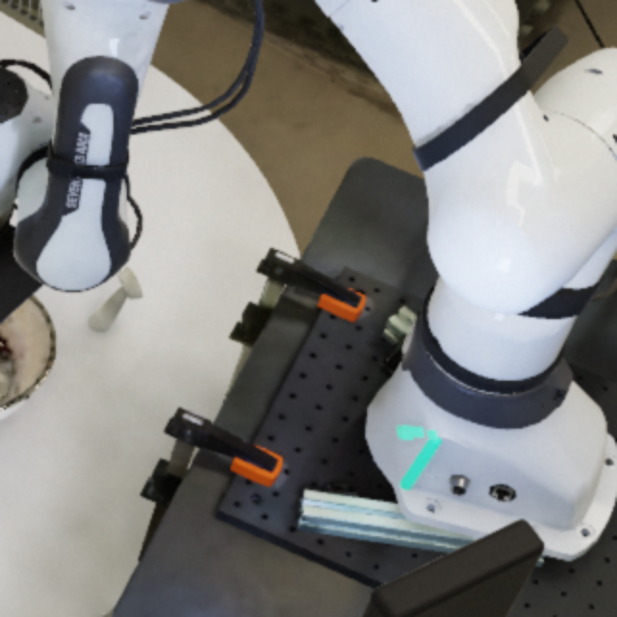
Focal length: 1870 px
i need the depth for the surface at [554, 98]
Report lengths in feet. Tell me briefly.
From where the picture was taken, the surface at [554, 98] is about 4.4 feet away.
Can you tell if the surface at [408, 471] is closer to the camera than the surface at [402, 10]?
no
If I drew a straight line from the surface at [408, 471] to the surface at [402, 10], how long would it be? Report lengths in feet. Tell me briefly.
Measured in 3D, the distance from the surface at [408, 471] to the surface at [402, 10] is 1.4 feet.
